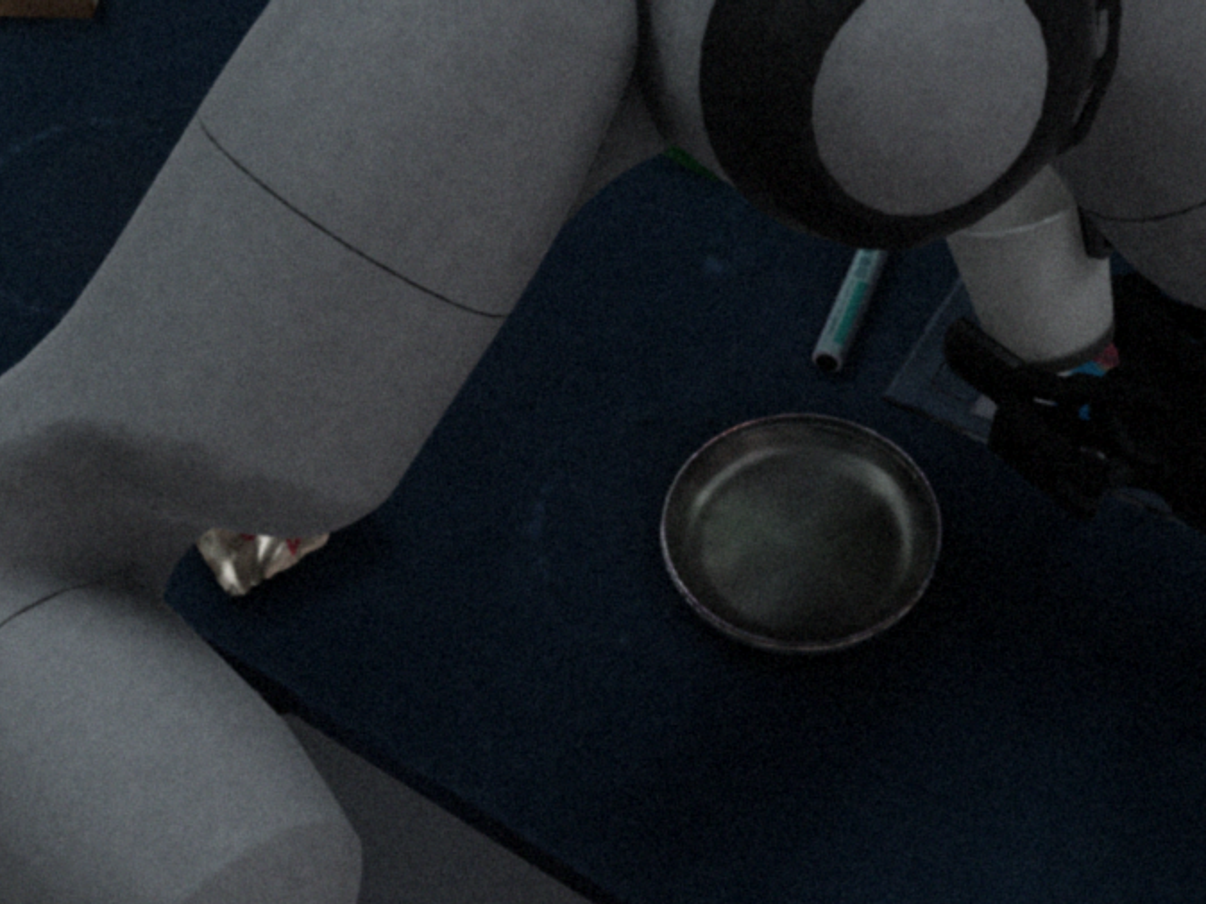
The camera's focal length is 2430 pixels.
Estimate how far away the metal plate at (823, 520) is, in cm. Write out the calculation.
Real span ≈ 13.6 cm
Edge pixels: (662, 530), (940, 530)
Apparent span = 940 - 662 = 278 px
Distance from the camera = focal length × real span / apparent span = 2430 × 13.6 / 278 = 118.9 cm
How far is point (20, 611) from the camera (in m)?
0.743
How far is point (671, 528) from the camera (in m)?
1.200
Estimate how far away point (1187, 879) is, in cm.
109.7
